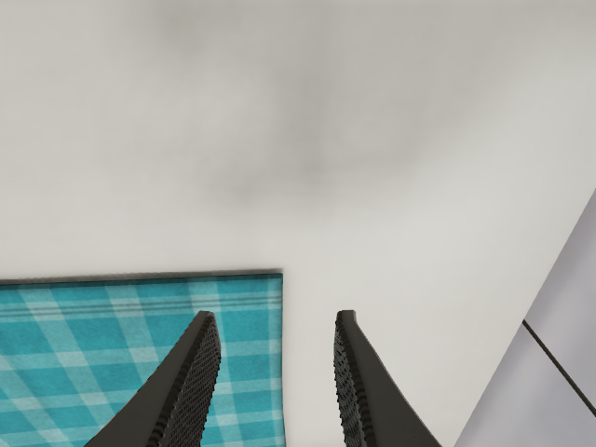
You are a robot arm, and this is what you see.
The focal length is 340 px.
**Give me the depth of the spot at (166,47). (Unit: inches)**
About 4.7 in.

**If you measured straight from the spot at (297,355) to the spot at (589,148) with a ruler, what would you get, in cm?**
Looks like 19.1 cm.

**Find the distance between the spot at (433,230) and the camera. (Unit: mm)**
177 mm, roughly.

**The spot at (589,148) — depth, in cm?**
Roughly 15.8 cm.

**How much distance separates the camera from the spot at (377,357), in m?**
Close to 0.096 m.

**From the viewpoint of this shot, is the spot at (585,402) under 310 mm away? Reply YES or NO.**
YES

